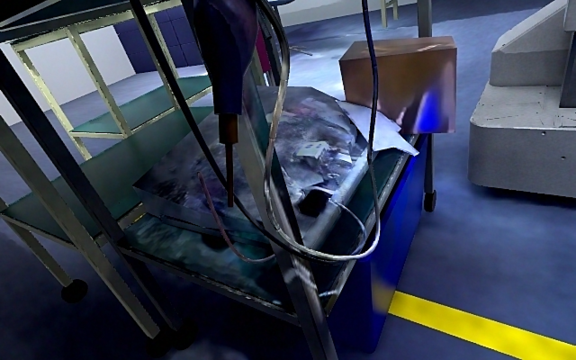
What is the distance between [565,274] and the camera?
2.326ft

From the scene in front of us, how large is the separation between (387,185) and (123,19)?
1.063m

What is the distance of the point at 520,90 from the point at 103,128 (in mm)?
1448

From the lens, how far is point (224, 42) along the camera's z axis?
0.516 feet

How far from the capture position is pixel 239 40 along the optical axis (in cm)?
15.9

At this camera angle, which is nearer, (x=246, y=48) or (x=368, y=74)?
(x=246, y=48)

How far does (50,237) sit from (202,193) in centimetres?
37.3

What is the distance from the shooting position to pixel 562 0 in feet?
3.029

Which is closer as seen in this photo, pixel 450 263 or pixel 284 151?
pixel 284 151

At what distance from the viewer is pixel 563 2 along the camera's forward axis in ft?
2.927

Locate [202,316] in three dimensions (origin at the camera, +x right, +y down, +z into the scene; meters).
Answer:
(-0.222, 0.356, 0.848)

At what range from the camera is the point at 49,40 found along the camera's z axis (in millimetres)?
1051

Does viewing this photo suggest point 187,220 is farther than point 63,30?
No

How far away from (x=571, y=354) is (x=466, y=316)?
168 millimetres

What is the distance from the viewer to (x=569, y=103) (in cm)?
81.8

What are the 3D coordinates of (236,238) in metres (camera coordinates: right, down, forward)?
(-0.082, 0.093, 0.514)

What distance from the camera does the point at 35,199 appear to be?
836mm
